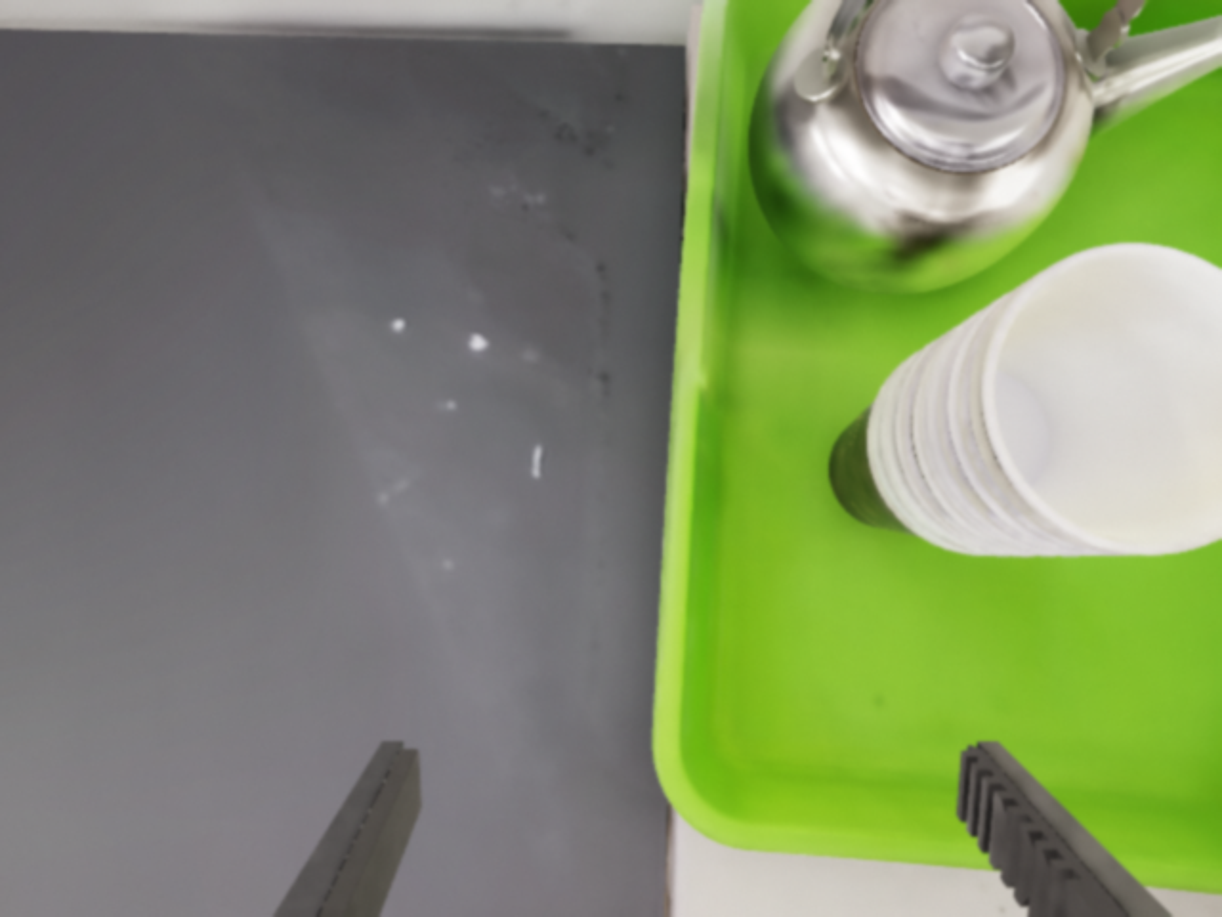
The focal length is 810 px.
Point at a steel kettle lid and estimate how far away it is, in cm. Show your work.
Position in the image: (990, 81)
Endpoints: (857, 86), (1063, 86)
Size in the image = 1063 - 857 = 206 px
True size ~ 7.3 cm
Distance from the camera = focal length * true size / size in the image = 810 * 7.3 / 206 = 28.7 cm
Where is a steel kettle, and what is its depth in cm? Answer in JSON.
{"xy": [837, 188], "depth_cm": 29.1}
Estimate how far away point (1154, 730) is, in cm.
34.0
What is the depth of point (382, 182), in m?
0.379
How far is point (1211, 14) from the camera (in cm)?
34.9
